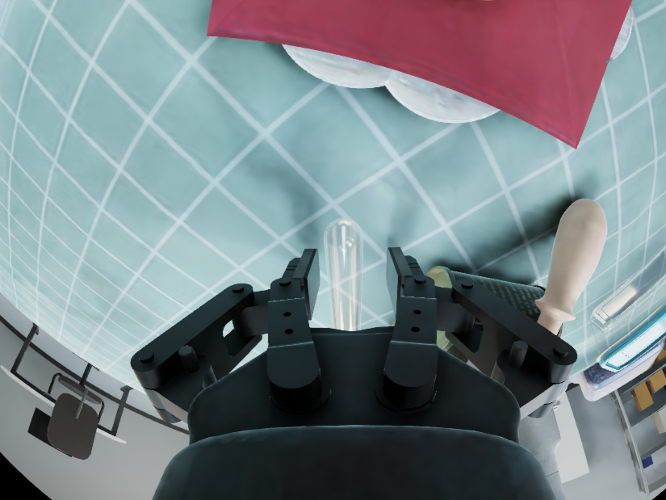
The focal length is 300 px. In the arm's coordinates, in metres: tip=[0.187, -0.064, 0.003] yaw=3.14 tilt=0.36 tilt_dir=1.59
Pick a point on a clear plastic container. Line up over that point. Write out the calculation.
Clear plastic container: pixel (605, 317)
Going straight down, the gripper lands at: (352, 252)
Gap right in the picture ≈ 0.242 m
Gap up in the picture ≈ -0.085 m
Picture right, in the arm's axes = (cos(yaw), sin(yaw)) = (cos(3.14), sin(3.14)) = (-1.000, 0.002)
Picture up, in the arm's axes = (-sin(yaw), cos(yaw)) = (-0.002, -1.000)
Move = gap right × picture right + gap up × picture up = 0.242 × (-1.000, 0.002) + (-0.085) × (-0.002, -1.000) = (-0.242, 0.085) m
New position = tip + move = (0.187, -0.064) + (-0.242, 0.085) = (-0.055, 0.021) m
Distance to move = √((-0.242)² + 0.085²) = 0.256 m
Lined up to begin with (within 0.02 m)? 0.256 ≥ 0.02, so no
